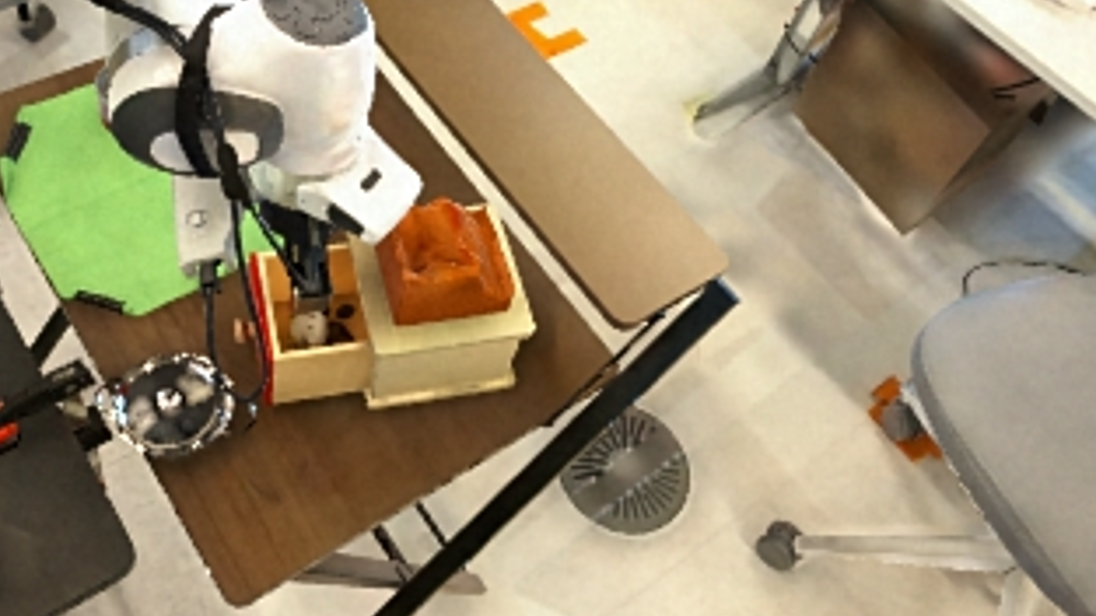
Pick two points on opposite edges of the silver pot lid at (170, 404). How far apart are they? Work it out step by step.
Actual size: about 9.8 cm
Edge pixels: (112, 404), (224, 404)
Size in pixels = 224 - 112 = 112 px
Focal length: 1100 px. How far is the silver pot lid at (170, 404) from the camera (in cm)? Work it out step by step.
Distance from the camera = focal length * actual size / size in pixels = 1100 * 9.8 / 112 = 96.2 cm
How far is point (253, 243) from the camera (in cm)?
115.2
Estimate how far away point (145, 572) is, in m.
1.62
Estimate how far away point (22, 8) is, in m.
2.14
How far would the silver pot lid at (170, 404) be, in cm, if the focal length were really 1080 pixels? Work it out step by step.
Distance from the camera = focal length * actual size / size in pixels = 1080 * 9.8 / 112 = 94.5 cm
